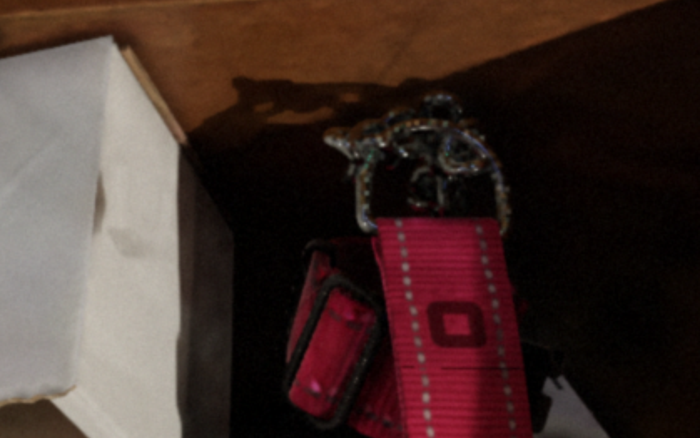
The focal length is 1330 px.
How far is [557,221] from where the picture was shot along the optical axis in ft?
1.11

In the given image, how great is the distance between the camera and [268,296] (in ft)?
1.21

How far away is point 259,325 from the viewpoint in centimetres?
38.1

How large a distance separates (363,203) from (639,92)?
0.238 feet

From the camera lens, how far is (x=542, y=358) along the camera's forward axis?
287mm

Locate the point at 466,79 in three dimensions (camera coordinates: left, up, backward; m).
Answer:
(-0.025, 0.030, -0.292)

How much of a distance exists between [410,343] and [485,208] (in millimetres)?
90

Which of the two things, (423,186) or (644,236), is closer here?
(423,186)

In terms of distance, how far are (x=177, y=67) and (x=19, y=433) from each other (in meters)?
0.10

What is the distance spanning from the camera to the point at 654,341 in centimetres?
39.5

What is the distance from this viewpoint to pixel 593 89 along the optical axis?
297 millimetres

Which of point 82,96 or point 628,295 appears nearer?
point 82,96

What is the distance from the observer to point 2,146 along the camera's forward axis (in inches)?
10.43

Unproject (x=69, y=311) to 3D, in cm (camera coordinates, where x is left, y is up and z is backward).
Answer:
(5.1, -1.7, -23.7)

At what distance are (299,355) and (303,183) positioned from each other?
58mm

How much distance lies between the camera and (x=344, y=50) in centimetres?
28.3

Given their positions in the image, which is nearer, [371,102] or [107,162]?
[107,162]
